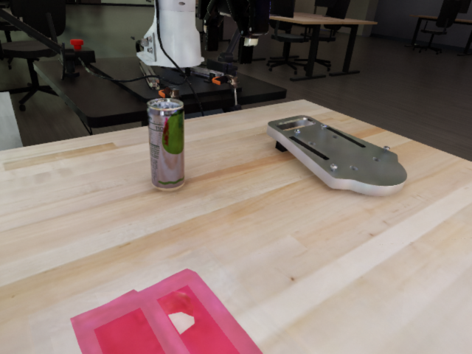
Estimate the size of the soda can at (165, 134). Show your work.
Actual size ≈ 14.0 cm
Edges: (165, 98), (166, 190)
Size in the image = sqrt((166 - 165)^2 + (190 - 98)^2) = 92 px
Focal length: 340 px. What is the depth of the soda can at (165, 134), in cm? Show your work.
Depth = focal length * actual size / size in the image = 340 * 14.0 / 92 = 51.7 cm
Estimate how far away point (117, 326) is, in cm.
31.8
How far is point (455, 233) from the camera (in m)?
0.487
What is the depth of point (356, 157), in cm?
62.5
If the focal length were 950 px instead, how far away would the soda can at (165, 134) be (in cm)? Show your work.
Depth = focal length * actual size / size in the image = 950 * 14.0 / 92 = 144.6 cm
